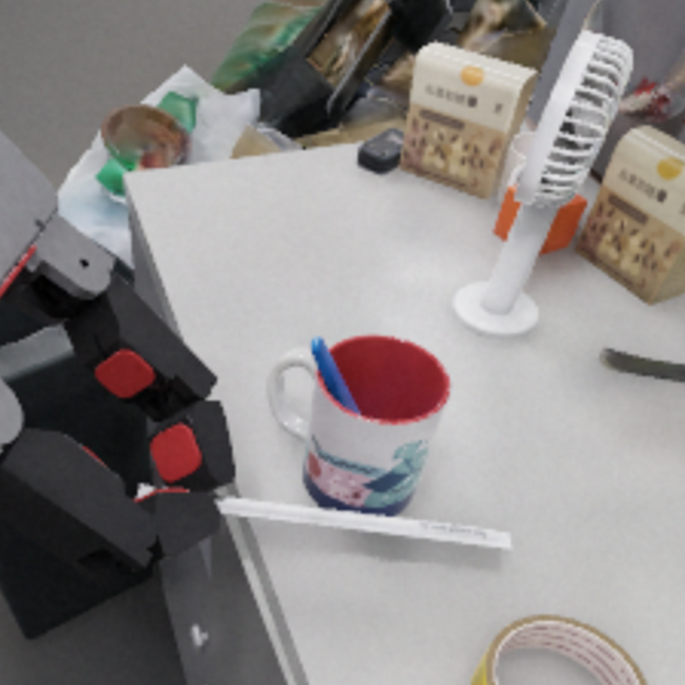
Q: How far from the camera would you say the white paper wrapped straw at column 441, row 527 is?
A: The white paper wrapped straw at column 441, row 527 appears at a camera distance of 43.1 cm.
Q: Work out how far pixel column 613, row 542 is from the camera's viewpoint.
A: The distance from the camera to pixel column 613, row 542 is 50.4 cm.
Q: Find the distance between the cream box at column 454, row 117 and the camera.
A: The cream box at column 454, row 117 has a depth from the camera of 80.8 cm.
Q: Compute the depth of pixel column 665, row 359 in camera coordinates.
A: The camera is separated from pixel column 665, row 359 by 66.6 cm.
